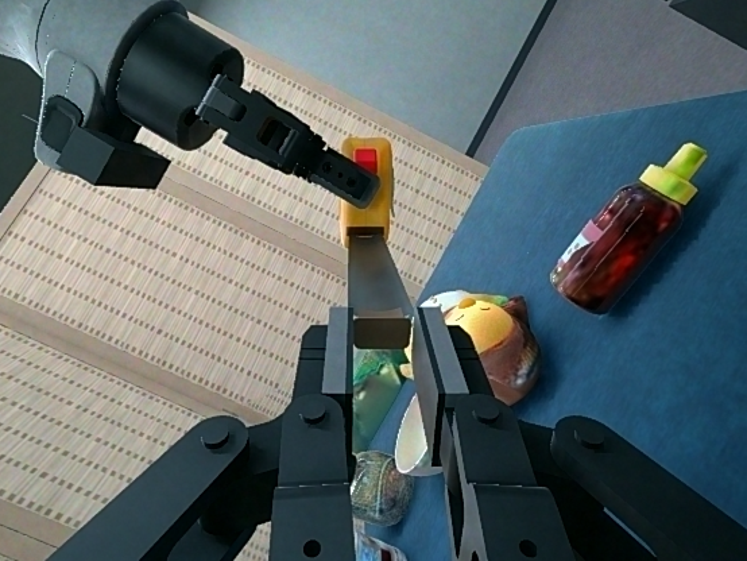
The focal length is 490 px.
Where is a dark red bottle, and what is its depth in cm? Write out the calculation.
Position in the image: (595, 266)
Edges: (569, 302), (661, 192)
Span in the image = sqrt((661 - 569)^2 + (302 - 192)^2) = 143 px
Real span ≈ 11.7 cm
Depth = focal length * real span / span in the image = 490 * 11.7 / 143 = 40.1 cm
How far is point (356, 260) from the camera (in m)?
0.222
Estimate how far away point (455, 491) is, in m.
0.102
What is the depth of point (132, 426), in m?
1.029
